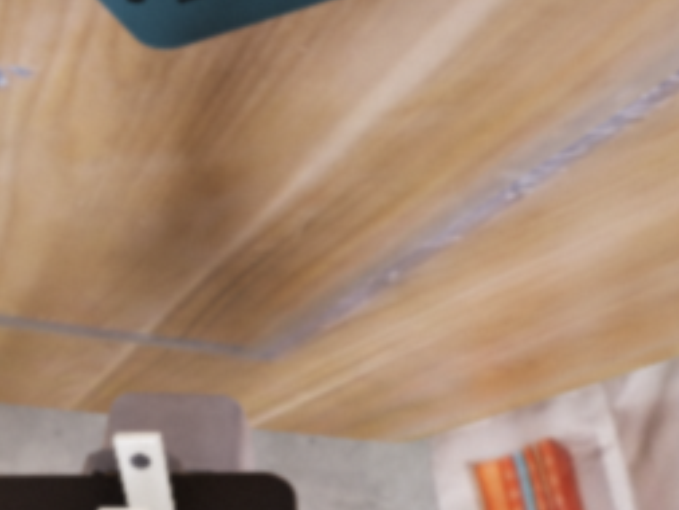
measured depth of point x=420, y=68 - 31.5 cm
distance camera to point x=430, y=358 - 63.4 cm
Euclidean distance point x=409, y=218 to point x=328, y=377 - 27.4 cm
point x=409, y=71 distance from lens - 31.6 cm
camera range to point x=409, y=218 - 42.4 cm
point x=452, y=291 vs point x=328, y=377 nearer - Point x=452, y=291
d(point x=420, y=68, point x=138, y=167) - 12.5 cm
